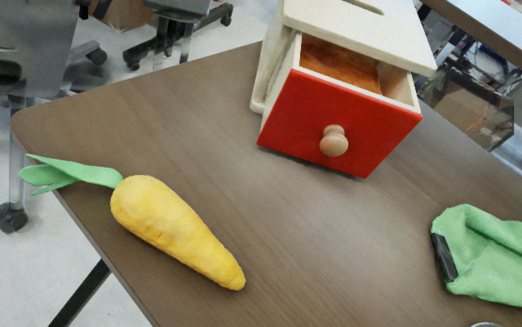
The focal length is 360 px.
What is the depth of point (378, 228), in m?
0.329
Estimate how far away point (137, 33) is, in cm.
154.9
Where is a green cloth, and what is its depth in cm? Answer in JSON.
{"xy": [487, 248], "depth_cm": 34.2}
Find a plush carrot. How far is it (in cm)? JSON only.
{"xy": [157, 220], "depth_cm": 22.9}
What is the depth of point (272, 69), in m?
0.340
